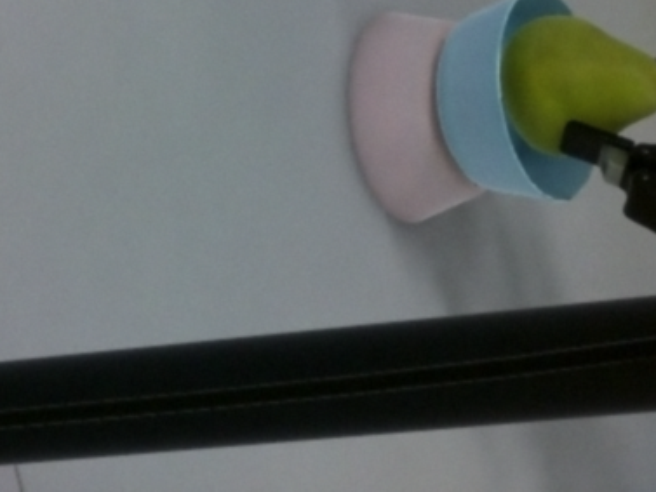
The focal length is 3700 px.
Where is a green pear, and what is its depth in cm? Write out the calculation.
Pixel: (604, 80)
Edges: (508, 113), (631, 45)
Span in pixels = √((631 - 508)² + (113 - 45)²) = 141 px
Physical span ≈ 7.6 cm
Distance from the camera = focal length × physical span / span in pixels = 3700 × 7.6 / 141 = 199.4 cm
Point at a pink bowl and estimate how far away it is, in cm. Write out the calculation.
Pixel: (408, 108)
Edges: (393, 12), (428, 216)
Span in pixels = √((428 - 393)² + (216 - 12)²) = 207 px
Physical span ≈ 11.6 cm
Distance from the camera = focal length × physical span / span in pixels = 3700 × 11.6 / 207 = 207.3 cm
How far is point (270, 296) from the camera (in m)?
1.951
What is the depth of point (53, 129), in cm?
180.3
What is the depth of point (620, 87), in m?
1.993
